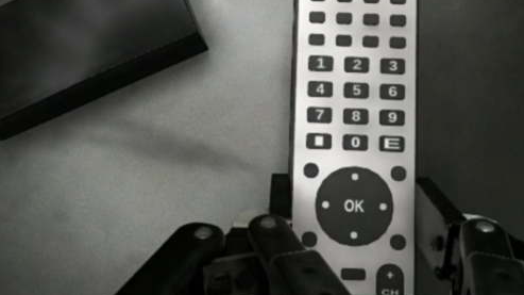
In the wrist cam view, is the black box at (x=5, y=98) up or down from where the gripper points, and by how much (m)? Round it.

0.03 meters up

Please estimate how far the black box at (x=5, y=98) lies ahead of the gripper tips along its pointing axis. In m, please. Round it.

0.04 meters

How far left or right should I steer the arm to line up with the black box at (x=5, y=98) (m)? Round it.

0.16 meters to the left

